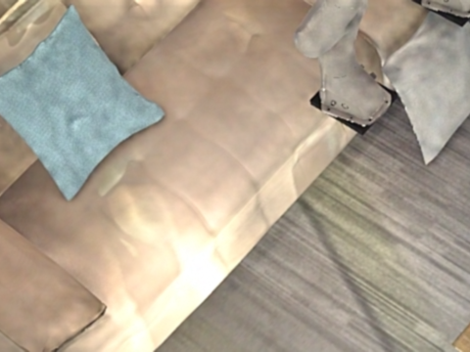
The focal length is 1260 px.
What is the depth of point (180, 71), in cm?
399.7
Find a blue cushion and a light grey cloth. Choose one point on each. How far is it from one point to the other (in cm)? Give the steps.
Blue cushion: at (80, 111), depth ≈ 374.8 cm
Light grey cloth: at (436, 86), depth ≈ 401.9 cm
Gap across the image ≈ 109.1 cm
Depth gap = 401.9 - 374.8 = 27.1 cm
Total distance = sqrt(gap across the image^2 + depth gap^2) = sqrt(109.1^2 + 27.1^2) = 112.4 cm
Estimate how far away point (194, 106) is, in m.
3.921
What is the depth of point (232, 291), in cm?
399.8
